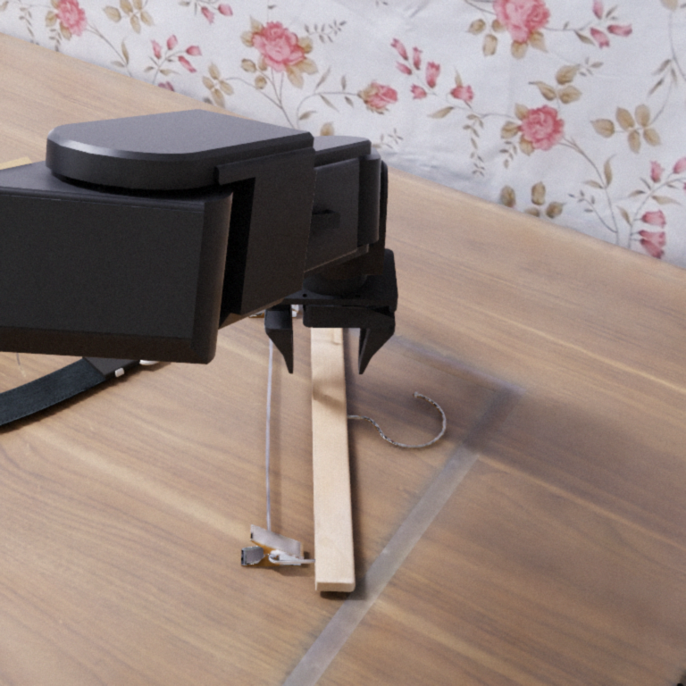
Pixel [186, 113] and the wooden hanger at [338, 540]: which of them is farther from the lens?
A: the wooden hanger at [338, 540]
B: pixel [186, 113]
A
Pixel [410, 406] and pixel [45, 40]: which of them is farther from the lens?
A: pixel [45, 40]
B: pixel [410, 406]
A
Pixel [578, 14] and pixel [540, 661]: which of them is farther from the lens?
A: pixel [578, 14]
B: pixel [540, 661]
A
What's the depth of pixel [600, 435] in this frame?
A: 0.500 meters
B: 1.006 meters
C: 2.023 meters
B
